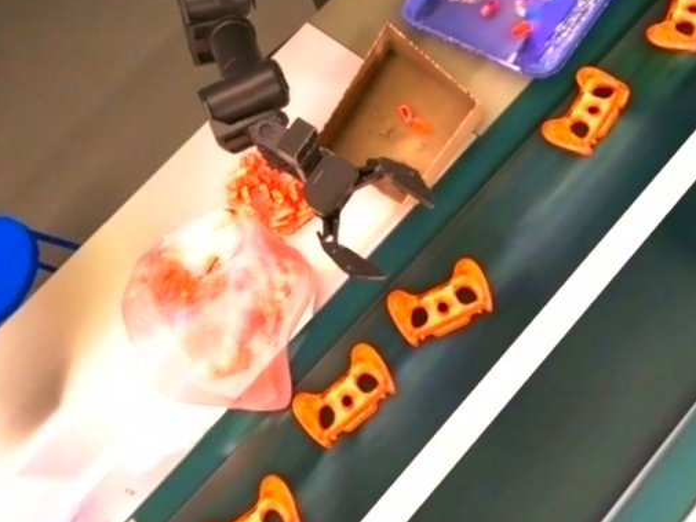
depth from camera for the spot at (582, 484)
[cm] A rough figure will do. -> 84
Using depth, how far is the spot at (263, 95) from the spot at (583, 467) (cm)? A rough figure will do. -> 64
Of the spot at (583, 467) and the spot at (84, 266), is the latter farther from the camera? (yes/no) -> Yes.
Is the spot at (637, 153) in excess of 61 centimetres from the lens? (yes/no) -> Yes.
